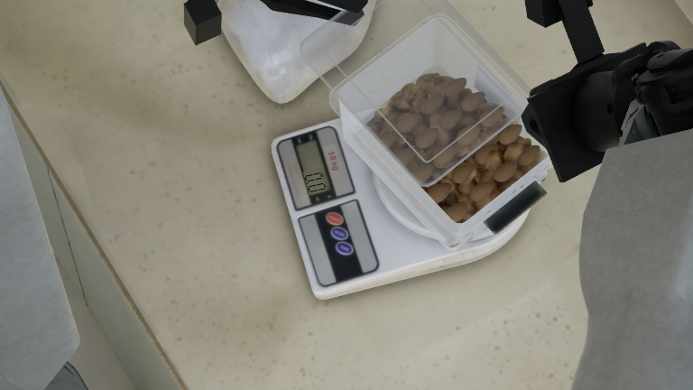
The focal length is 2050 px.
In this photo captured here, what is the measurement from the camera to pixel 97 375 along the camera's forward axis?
100.24 inches

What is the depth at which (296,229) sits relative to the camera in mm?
1771

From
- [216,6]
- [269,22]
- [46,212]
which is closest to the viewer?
[216,6]

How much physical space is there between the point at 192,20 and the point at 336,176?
7.88 inches

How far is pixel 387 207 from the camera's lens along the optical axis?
1.757 m

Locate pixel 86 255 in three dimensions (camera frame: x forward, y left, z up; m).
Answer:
(2.192, 0.278, -0.065)

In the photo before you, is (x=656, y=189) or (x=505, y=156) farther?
(x=505, y=156)

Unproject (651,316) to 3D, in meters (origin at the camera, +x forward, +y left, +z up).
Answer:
(1.237, -0.184, -0.073)

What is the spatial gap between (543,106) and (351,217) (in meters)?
0.359

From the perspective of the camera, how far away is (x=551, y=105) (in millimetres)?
1449

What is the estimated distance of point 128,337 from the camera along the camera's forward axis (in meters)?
2.210

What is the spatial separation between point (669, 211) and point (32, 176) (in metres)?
1.170

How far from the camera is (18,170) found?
112.1 centimetres

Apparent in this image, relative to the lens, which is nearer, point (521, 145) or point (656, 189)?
point (656, 189)

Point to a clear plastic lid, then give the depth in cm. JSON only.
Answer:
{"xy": [428, 127], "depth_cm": 168.2}

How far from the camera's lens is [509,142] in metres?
1.717

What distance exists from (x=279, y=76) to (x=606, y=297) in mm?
611

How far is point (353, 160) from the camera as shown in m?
1.789
